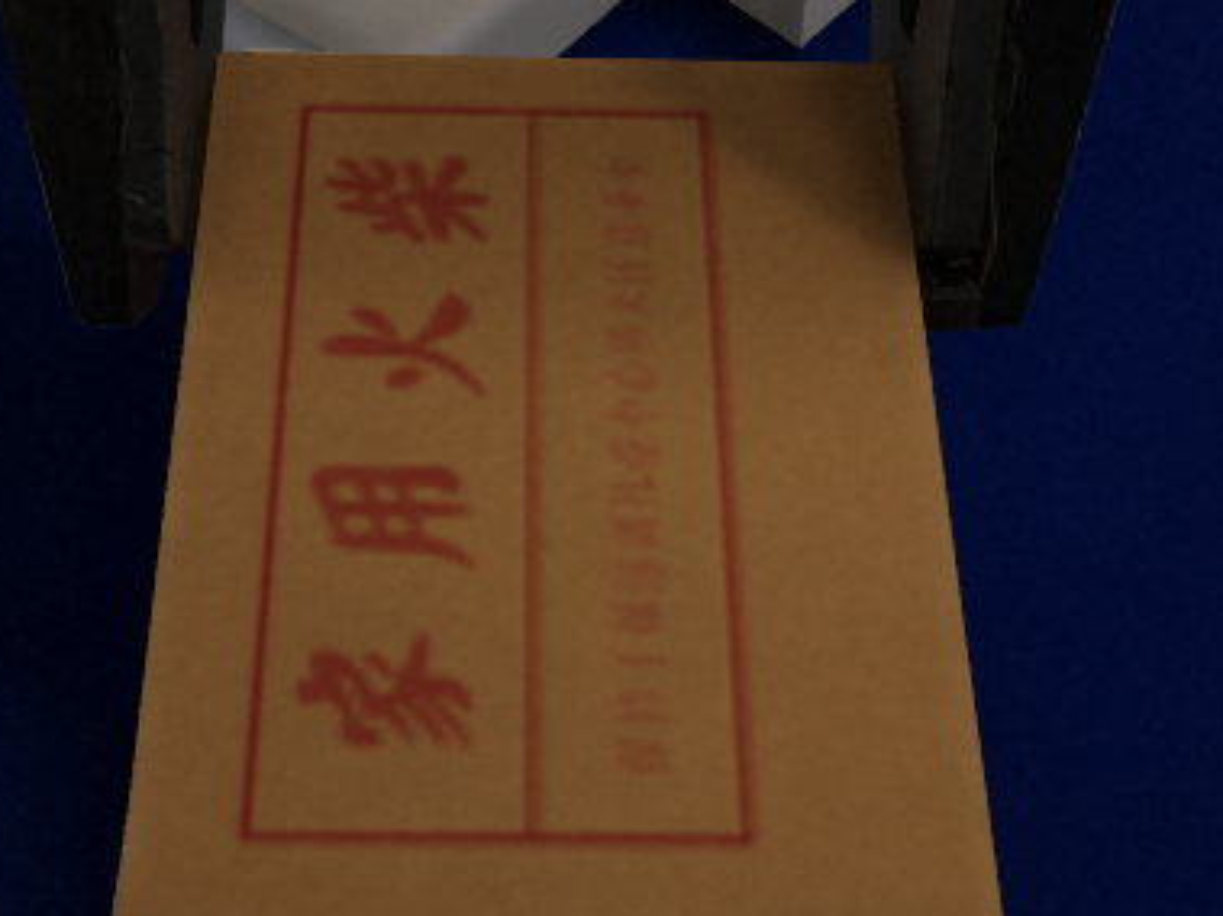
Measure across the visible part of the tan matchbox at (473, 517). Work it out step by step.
True span ≈ 3.6 cm
Edges: (168, 481), (958, 575)
Apparent span = √((958 - 168)² + (575 - 481)²) = 796 px
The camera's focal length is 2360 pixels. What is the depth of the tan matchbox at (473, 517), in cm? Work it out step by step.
Depth = focal length × true span / apparent span = 2360 × 3.6 / 796 = 10.7 cm
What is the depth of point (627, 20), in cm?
20.7
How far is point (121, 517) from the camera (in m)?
0.171
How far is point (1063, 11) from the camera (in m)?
0.110
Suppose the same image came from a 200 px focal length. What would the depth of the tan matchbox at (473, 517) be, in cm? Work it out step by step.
Depth = focal length × true span / apparent span = 200 × 3.6 / 796 = 0.9 cm
